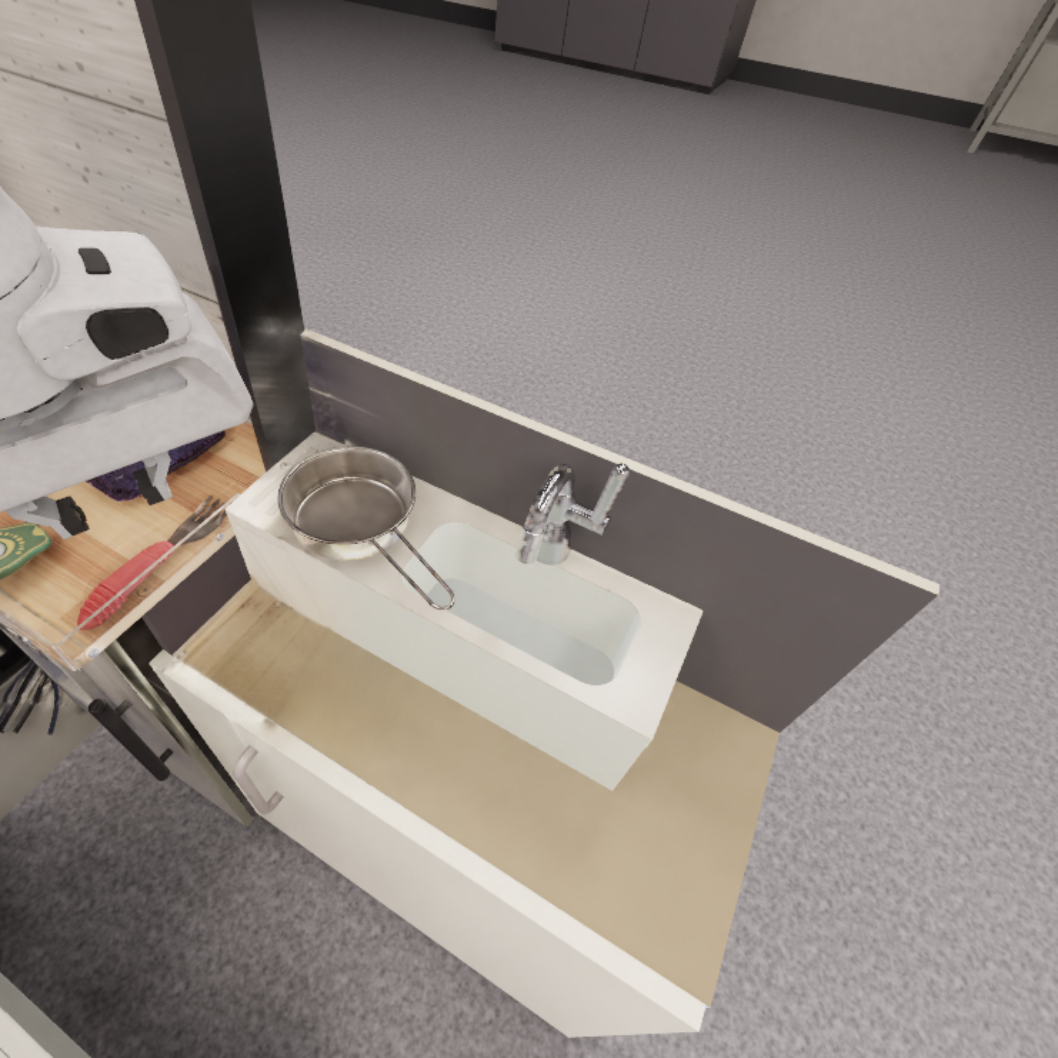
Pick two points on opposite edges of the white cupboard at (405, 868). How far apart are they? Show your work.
Actual size ~ 44.7 cm
Edge pixels: (200, 734), (656, 1033)
Size in pixels = sqrt((656 - 200)**2 + (1033 - 734)**2) = 545 px
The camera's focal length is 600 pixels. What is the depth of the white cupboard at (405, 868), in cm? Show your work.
Distance = focal length * actual size / size in pixels = 600 * 44.7 / 545 = 49.2 cm
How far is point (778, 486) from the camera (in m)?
1.29
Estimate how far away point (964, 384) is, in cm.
157.4
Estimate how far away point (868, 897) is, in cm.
79.0
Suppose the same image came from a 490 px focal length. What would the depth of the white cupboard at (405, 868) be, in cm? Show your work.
Distance = focal length * actual size / size in pixels = 490 * 44.7 / 545 = 40.2 cm
